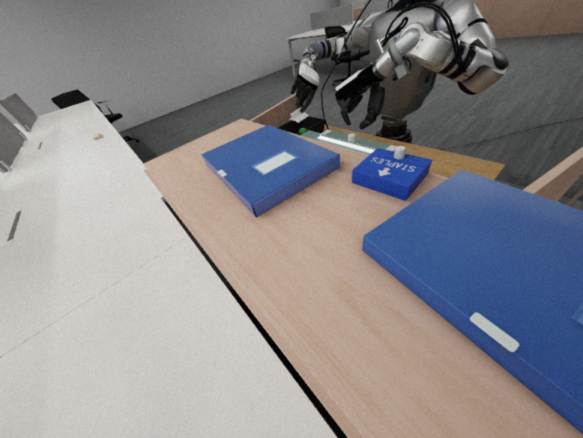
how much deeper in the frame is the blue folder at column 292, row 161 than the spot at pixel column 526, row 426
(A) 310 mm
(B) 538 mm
(A) 310 mm
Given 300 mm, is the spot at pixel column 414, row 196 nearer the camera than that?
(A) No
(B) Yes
(A) No
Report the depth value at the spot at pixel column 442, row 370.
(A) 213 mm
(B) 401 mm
(A) 213 mm
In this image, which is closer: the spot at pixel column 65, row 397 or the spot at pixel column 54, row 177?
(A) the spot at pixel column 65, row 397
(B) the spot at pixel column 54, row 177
(A) the spot at pixel column 65, row 397
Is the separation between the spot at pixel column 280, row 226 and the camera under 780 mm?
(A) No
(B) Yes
(B) Yes
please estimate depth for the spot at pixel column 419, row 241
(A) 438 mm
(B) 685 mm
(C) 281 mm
(C) 281 mm
